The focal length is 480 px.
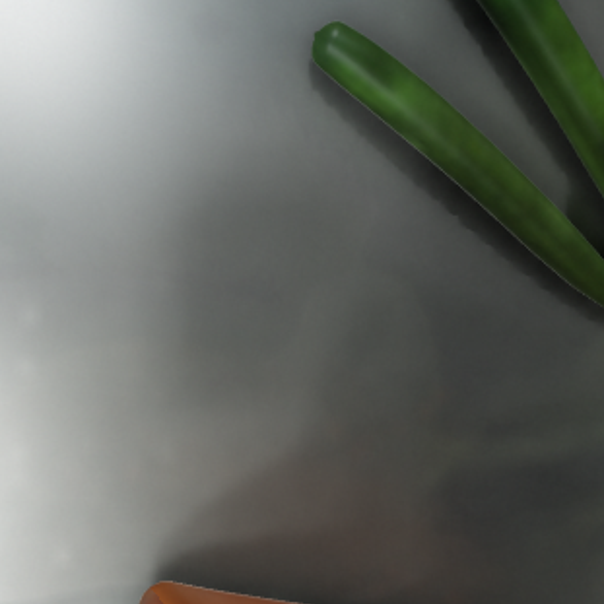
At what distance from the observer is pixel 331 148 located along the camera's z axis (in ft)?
0.85

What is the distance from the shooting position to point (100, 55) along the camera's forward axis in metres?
0.21

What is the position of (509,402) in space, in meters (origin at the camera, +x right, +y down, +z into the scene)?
(0.111, 0.062, 0.312)

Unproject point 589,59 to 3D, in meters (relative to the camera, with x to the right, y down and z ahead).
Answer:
(0.128, -0.112, 0.296)

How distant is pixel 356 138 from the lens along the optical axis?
0.873 ft

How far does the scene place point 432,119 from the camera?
25.8cm

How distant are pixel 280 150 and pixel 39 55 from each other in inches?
4.49

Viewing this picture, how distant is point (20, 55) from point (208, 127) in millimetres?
85

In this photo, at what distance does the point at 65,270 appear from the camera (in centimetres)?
19.7

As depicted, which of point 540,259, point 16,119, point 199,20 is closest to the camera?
point 16,119

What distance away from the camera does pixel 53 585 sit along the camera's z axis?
189 mm

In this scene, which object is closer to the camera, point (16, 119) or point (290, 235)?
point (16, 119)

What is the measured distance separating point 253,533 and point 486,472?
145 mm

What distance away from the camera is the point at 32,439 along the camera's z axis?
187mm

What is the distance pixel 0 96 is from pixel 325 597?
0.29 m

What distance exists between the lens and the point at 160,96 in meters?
0.22

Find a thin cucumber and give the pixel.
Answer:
[529, 18]
